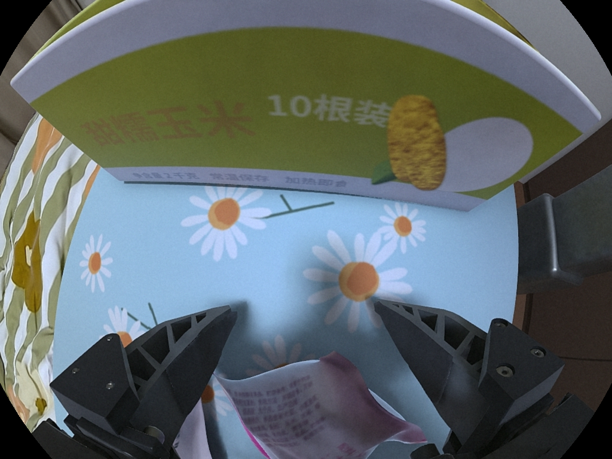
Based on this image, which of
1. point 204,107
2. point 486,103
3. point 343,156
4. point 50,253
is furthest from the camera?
point 50,253

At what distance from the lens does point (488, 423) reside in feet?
0.100

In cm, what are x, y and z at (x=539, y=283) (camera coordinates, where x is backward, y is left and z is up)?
(-20.5, -32.3, -7.5)

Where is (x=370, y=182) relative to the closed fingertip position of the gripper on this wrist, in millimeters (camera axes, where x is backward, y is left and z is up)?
(-24, -41, 72)

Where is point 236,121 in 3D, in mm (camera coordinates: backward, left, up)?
(-93, 31, 48)

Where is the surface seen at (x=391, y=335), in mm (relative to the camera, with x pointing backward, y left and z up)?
(-95, -39, -48)

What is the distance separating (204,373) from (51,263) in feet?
1.773

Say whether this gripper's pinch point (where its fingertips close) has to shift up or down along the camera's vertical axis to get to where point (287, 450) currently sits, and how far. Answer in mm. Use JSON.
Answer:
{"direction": "down", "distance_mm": 51}

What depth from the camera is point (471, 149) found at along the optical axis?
0.092m

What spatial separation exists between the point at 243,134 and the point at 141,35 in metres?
0.066

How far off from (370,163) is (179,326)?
0.402 feet

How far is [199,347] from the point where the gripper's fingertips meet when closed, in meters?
0.059

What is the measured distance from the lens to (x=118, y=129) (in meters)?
0.093

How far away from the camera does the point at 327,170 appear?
13.1cm

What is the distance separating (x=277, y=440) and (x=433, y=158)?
0.151 meters

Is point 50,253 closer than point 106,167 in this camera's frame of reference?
No

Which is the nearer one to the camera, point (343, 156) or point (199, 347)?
point (199, 347)

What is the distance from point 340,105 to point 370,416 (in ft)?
0.408

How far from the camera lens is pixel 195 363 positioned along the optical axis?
0.221 ft

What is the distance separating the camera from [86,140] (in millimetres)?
98

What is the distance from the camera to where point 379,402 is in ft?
0.287

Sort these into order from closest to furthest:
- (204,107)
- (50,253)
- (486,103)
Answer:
(486,103), (204,107), (50,253)

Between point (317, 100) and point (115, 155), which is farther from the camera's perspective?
point (115, 155)

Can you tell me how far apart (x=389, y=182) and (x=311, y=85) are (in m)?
0.086

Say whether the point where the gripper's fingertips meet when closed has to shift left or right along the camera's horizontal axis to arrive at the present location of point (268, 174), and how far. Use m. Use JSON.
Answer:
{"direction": "left", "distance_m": 0.022}

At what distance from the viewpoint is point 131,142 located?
10.6 centimetres

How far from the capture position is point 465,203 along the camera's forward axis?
148mm
